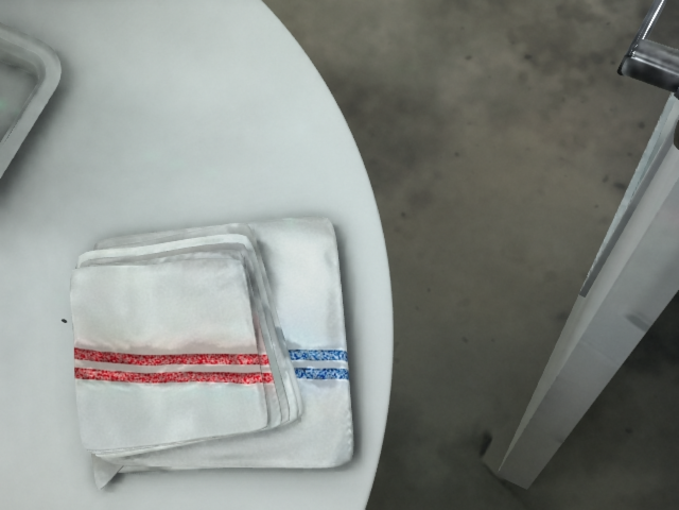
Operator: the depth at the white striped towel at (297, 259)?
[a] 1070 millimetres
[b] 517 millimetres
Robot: a
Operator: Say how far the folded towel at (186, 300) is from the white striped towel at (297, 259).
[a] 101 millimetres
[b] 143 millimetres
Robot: a
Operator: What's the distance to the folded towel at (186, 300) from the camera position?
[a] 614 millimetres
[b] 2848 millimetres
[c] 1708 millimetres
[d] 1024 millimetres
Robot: d
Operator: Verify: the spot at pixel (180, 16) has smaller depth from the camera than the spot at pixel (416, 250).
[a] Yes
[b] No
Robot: a
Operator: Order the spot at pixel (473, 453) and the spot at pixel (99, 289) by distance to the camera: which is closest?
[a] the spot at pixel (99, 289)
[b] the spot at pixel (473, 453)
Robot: a
